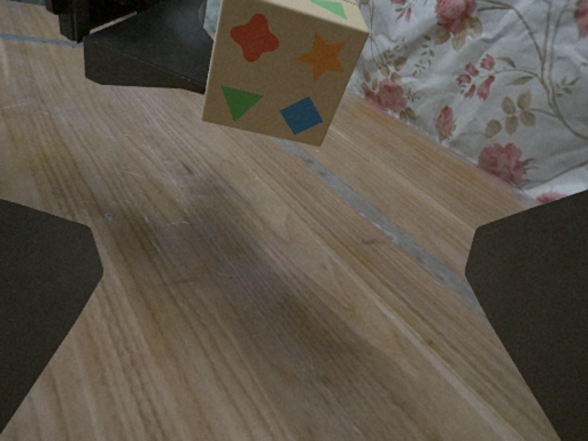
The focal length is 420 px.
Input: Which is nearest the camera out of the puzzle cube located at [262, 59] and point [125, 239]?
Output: puzzle cube located at [262, 59]
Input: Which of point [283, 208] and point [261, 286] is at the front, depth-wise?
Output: point [261, 286]
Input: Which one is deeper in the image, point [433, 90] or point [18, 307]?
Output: point [433, 90]
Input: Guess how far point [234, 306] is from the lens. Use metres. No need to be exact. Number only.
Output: 0.24
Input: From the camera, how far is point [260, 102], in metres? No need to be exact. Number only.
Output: 0.16
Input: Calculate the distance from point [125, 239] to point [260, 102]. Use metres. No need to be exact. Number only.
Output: 0.16
